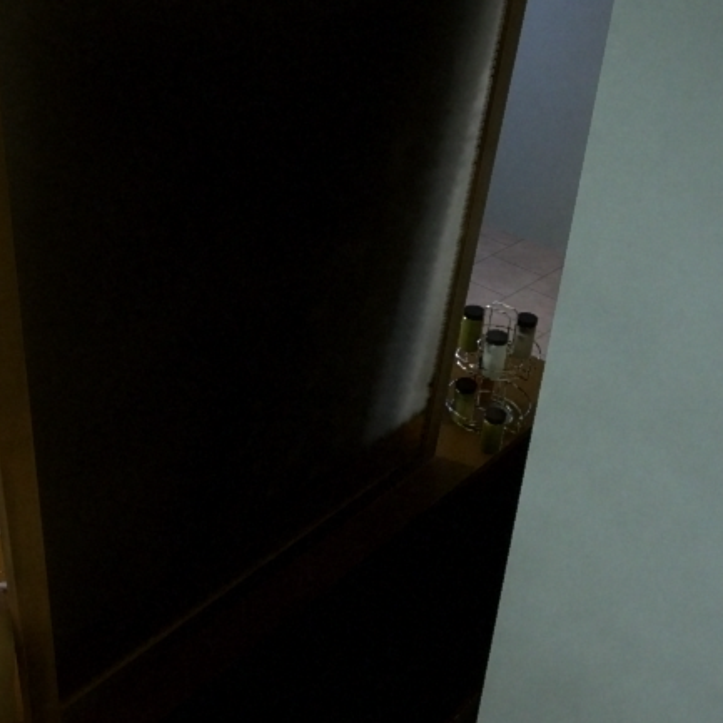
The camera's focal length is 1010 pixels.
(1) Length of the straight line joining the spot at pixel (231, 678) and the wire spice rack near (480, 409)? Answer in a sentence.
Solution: The vector from the spot at pixel (231, 678) to the wire spice rack near (480, 409) has a length of 0.81 m.
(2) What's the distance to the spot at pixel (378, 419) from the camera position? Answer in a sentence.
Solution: The camera sees the spot at pixel (378, 419) at a depth of 1.71 m.
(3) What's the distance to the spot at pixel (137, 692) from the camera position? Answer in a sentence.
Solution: From where the picture was taken, the spot at pixel (137, 692) is about 1.44 m away.
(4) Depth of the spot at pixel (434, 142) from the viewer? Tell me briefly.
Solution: The depth of the spot at pixel (434, 142) is 1.46 m.
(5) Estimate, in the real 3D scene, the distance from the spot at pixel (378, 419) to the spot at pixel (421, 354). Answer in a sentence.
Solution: The estimated distance from the spot at pixel (421, 354) to the spot at pixel (378, 419) is 0.13 m.
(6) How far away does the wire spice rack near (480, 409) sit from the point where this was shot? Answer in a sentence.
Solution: The range from the camera to the wire spice rack near (480, 409) is 2.09 m.
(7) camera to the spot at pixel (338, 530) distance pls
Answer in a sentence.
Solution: Looking through the camera, the spot at pixel (338, 530) is about 1.76 m away.
